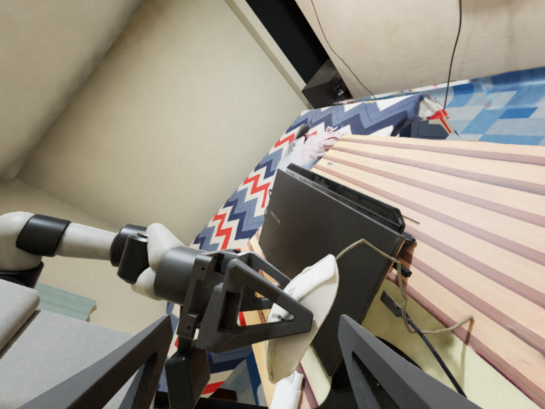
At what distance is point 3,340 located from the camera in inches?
11.46

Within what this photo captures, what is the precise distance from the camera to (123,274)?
0.214 meters

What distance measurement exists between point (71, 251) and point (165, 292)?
0.433 m

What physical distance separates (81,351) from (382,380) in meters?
0.555

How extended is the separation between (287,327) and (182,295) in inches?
3.87

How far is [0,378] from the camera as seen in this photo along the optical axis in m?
0.272

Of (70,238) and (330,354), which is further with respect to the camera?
(70,238)

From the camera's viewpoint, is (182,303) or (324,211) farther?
(324,211)

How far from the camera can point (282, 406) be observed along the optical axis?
295mm

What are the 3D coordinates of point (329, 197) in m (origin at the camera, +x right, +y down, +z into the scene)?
(0.089, -0.008, 0.323)

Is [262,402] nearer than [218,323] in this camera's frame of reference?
No

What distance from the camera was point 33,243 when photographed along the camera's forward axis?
0.382 metres

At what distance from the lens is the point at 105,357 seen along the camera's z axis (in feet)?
0.205

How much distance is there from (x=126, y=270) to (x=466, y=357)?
38.5 cm

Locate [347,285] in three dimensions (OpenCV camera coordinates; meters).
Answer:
(0.098, 0.109, 0.271)

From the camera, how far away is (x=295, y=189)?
421 millimetres

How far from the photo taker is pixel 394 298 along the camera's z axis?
303 millimetres

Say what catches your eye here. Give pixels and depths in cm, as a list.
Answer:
- black cable (420, 332): 19.5 cm
- white computer mouse (317, 278): 17.3 cm
- thin mouse cord (390, 258): 19.4 cm
